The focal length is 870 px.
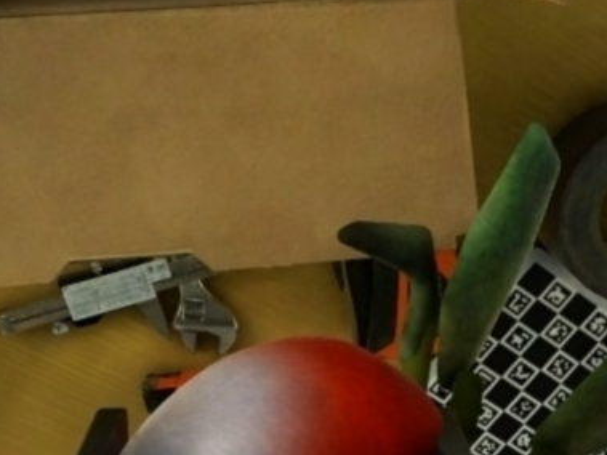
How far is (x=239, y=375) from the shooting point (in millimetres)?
183

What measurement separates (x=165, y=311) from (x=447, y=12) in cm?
34.3

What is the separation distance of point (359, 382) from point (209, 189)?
122 mm

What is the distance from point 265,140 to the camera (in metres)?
0.285

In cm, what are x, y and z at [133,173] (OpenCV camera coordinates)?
(-5.5, -1.7, 28.1)

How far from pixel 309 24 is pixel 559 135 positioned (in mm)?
316

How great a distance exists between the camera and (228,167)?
284 mm

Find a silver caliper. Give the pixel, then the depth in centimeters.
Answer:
(80, 300), 55.4 centimeters

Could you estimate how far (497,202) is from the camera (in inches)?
9.51

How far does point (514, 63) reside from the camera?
54.5cm

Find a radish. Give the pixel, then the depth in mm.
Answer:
[303, 401], 172 mm

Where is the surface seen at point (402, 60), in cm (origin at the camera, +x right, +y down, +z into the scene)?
(3.3, -5.6, 29.0)

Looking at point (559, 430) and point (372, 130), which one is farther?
point (372, 130)

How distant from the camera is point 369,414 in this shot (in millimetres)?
172

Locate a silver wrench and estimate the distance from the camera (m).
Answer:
(191, 322), 0.572 m

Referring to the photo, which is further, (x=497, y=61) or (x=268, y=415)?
(x=497, y=61)

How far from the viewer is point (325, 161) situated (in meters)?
0.285

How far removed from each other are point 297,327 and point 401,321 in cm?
8.1

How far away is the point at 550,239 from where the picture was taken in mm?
561

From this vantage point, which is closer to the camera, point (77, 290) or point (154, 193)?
point (154, 193)
